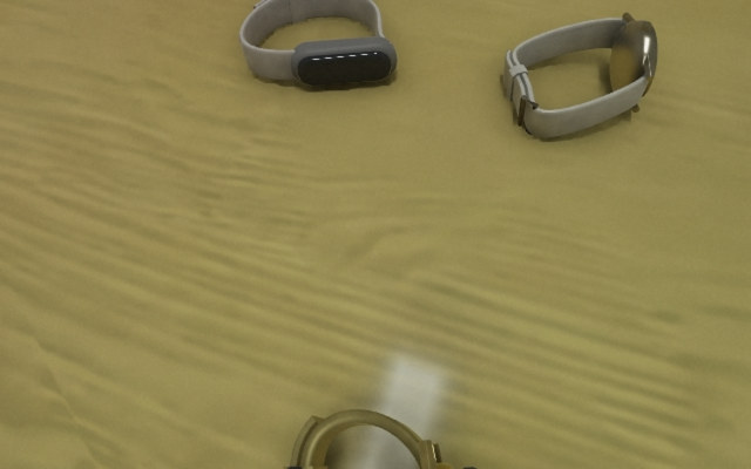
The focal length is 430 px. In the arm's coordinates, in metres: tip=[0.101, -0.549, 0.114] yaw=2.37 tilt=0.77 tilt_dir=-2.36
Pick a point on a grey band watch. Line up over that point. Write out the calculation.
Grey band watch: pixel (376, 62)
Spot straight below the gripper: below the picture
Error right in the picture ≈ -0.002 m
Error up in the picture ≈ 0.167 m
Picture right, in the arm's axes = (cos(yaw), sin(yaw)) = (cos(2.37), sin(2.37)) = (-0.717, 0.697)
Picture up, in the arm's axes = (-sin(yaw), cos(yaw)) = (-0.697, -0.717)
Move = error right × picture right + error up × picture up = -0.002 × (-0.717, 0.697) + 0.167 × (-0.697, -0.717) = (-0.115, -0.121) m
New position = tip + move = (0.101, -0.549) + (-0.115, -0.121) = (-0.014, -0.670) m
Length of the move = √((-0.115)² + (-0.121)²) = 0.167 m
Lined up already (within 0.02 m)? 0.167 ≥ 0.02, so no
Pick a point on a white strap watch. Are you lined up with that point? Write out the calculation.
White strap watch: pixel (627, 53)
Spot straight below the gripper: below the picture
Error right in the picture ≈ 0.105 m
Error up in the picture ≈ 0.160 m
Picture right, in the arm's axes = (cos(yaw), sin(yaw)) = (cos(2.37), sin(2.37)) = (-0.717, 0.697)
Picture up, in the arm's axes = (-sin(yaw), cos(yaw)) = (-0.697, -0.717)
Move = error right × picture right + error up × picture up = 0.105 × (-0.717, 0.697) + 0.160 × (-0.697, -0.717) = (-0.187, -0.042) m
New position = tip + move = (0.101, -0.549) + (-0.187, -0.042) = (-0.086, -0.591) m
Length of the move = √((-0.187)² + (-0.042)²) = 0.192 m
Lined up (within 0.02 m)? 0.192 ≥ 0.02, so no
